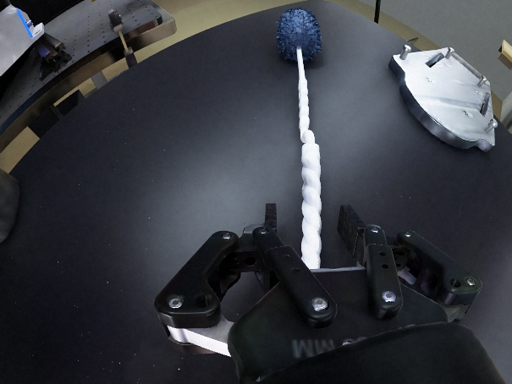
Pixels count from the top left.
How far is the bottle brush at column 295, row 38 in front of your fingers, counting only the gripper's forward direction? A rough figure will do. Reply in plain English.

The gripper's remaining advance to be level with the bottle brush at column 295, row 38 is 5 in.

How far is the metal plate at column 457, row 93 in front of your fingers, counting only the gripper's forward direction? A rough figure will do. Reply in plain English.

The gripper's remaining advance to be level with the metal plate at column 457, row 93 is 5 in.

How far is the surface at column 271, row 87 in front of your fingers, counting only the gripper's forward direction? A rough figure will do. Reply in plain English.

The gripper's remaining advance to be level with the surface at column 271, row 87 is 5 in.

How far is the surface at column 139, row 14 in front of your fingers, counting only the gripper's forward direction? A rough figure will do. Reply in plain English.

The gripper's remaining advance to be level with the surface at column 139, row 14 is 9 in.

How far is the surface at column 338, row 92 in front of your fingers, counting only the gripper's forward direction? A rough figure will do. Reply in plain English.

The gripper's remaining advance to be level with the surface at column 338, row 92 is 5 in.

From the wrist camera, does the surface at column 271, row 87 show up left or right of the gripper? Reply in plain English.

In this image, the surface at column 271, row 87 sits on the gripper's left.

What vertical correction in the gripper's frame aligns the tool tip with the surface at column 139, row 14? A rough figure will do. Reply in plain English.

The gripper's vertical error to the surface at column 139, row 14, expressed in its own frame, is 11 in up.

